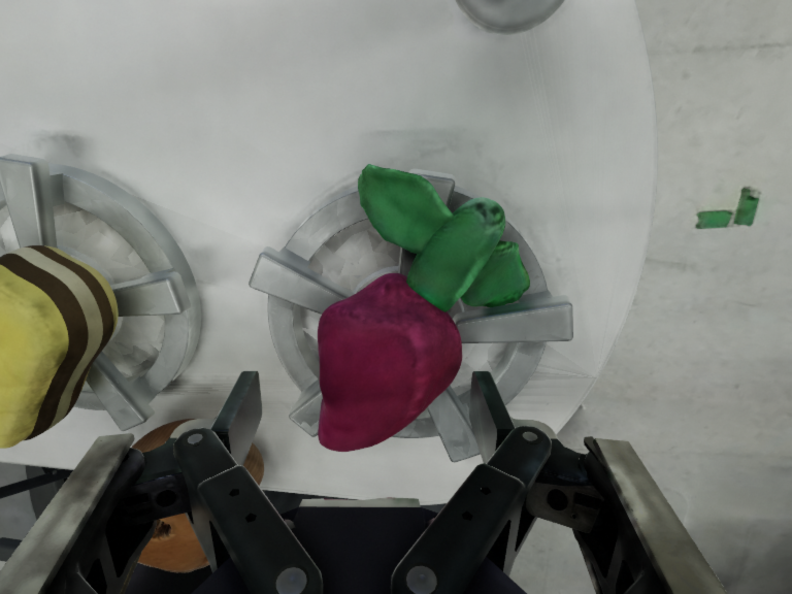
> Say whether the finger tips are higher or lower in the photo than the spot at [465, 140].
lower
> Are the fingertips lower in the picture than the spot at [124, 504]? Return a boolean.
false
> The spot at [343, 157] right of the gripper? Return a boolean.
false
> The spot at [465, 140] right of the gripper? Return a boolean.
true
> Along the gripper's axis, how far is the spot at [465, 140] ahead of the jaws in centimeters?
3.4
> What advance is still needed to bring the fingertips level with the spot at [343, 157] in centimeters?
4.0
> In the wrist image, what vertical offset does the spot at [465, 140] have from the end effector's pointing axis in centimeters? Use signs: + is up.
9.1
